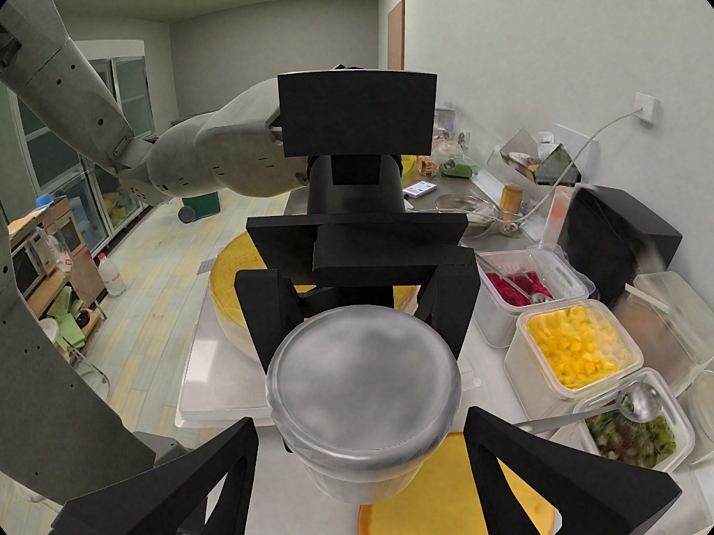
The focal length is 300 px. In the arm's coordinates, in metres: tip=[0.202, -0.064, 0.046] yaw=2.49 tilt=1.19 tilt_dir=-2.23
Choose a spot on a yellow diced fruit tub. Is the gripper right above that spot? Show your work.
Yellow diced fruit tub: at (519, 362)
Spot straight below the gripper: (359, 462)
Gap right in the picture: about 0.245 m
Gap up in the picture: about 0.177 m
Picture right, in the arm's axes = (cos(yaw), sin(yaw)) = (cos(2.49), sin(2.49)) = (-0.795, 0.606)
Picture up, in the arm's axes = (-sin(yaw), cos(yaw)) = (-0.606, -0.795)
Move = gap right * picture right + gap up * picture up = 0.245 * (-0.795, 0.606) + 0.177 * (-0.606, -0.795) = (-0.302, 0.008) m
Target = tip + move = (0.202, -0.064) + (-0.302, 0.008) = (-0.100, -0.056) m
Length of the move = sqrt((-0.302)^2 + 0.008^2) = 0.302 m
Lined up (within 0.02 m)? 0.302 >= 0.02, so no
